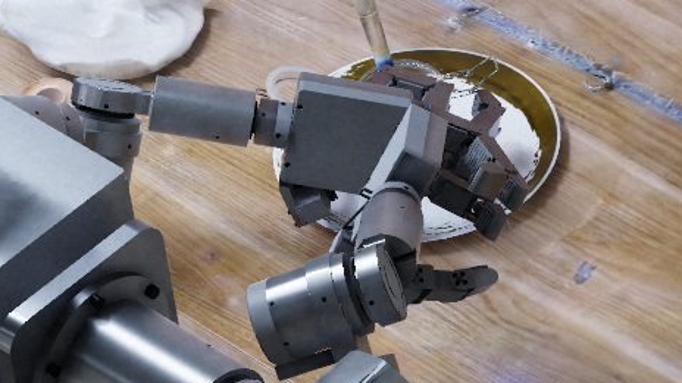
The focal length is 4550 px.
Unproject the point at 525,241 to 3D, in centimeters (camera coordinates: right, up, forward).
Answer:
(16.4, -4.5, 405.0)

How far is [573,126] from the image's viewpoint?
13.630 ft

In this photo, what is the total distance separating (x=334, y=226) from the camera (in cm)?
406.7

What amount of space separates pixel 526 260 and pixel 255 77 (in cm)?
37.0

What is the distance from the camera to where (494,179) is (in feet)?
12.05

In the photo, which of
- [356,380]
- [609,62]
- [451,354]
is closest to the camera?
[356,380]

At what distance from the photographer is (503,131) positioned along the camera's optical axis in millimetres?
4155

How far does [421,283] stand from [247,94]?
38.0cm

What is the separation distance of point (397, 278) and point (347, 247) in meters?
0.15

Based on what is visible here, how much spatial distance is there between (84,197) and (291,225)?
2.753 feet

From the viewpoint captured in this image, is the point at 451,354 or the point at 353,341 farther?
the point at 451,354

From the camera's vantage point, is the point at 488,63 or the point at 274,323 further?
the point at 488,63

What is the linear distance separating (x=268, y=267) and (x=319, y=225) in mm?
68

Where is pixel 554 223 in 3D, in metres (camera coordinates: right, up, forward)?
(0.191, -0.029, 4.063)

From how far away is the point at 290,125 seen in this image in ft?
13.03

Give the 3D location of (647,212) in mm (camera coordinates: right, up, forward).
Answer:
(274, -18, 4061)

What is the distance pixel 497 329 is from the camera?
3972mm

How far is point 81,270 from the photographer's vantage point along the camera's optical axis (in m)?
3.24

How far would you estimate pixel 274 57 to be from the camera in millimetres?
4270

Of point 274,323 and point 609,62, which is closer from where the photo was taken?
point 274,323

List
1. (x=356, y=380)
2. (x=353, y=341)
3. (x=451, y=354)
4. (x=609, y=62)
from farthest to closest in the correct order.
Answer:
(x=609, y=62)
(x=451, y=354)
(x=353, y=341)
(x=356, y=380)

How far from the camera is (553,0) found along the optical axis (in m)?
4.29

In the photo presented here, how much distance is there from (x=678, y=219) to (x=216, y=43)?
511 millimetres
